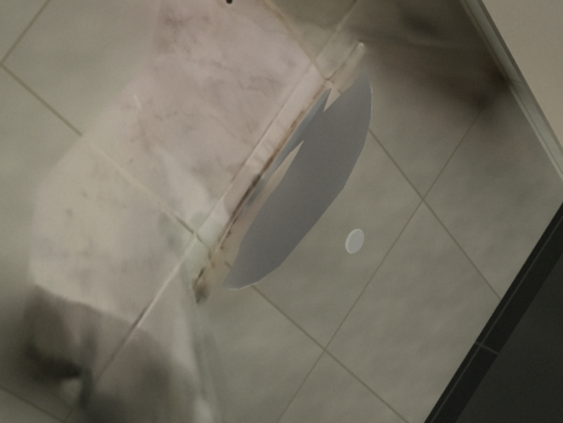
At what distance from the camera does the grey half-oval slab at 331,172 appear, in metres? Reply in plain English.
1.72 metres or so.
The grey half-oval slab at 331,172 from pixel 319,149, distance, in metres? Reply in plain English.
0.05 metres or so.
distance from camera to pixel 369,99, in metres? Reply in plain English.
Its depth is about 1.73 metres.
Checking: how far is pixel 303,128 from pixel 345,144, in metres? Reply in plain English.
Somewhere around 0.10 metres.
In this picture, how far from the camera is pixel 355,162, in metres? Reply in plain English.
Close to 1.75 metres.
